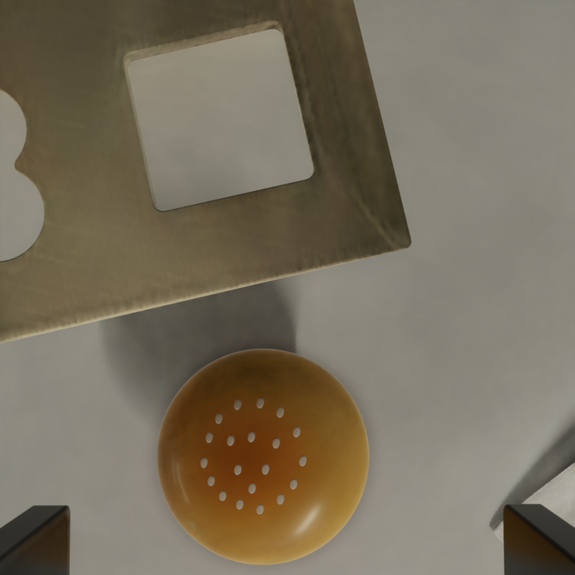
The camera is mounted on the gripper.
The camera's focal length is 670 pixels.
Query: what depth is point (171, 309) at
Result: approx. 27.0 cm
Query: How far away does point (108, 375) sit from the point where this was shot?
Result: approx. 26.9 cm
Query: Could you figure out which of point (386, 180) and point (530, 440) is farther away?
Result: point (530, 440)
